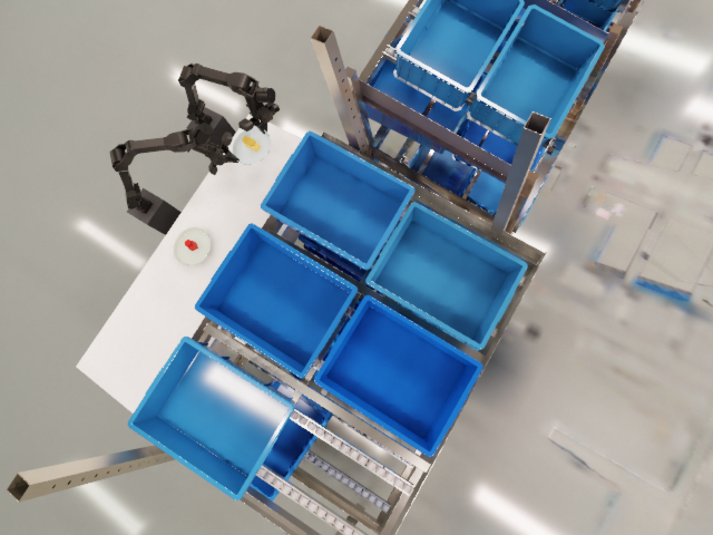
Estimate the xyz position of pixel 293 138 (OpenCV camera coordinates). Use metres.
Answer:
(-0.292, -0.598, 2.076)

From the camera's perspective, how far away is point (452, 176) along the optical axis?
8.055 ft

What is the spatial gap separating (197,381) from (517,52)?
1749mm

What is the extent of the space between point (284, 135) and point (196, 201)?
0.513 meters

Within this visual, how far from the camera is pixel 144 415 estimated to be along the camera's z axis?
1604 millimetres

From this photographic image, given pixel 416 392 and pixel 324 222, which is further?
pixel 324 222

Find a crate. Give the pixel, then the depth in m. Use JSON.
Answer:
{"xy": [536, 80], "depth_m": 1.671}

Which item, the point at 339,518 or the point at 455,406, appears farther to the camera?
the point at 339,518

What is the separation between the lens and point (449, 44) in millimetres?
1685

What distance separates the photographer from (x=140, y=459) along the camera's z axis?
148.5cm

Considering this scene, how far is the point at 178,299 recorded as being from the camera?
1.967 m

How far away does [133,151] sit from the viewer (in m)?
1.740

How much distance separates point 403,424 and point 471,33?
149.0 cm

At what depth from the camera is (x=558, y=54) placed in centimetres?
166.4

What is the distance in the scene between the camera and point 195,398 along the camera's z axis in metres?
1.718

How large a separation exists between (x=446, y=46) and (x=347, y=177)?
61.9cm

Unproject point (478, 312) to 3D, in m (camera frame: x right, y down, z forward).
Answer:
(0.471, 0.174, 1.724)

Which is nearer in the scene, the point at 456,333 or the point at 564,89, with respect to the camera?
the point at 456,333

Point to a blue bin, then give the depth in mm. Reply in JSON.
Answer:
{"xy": [266, 312], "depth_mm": 1765}
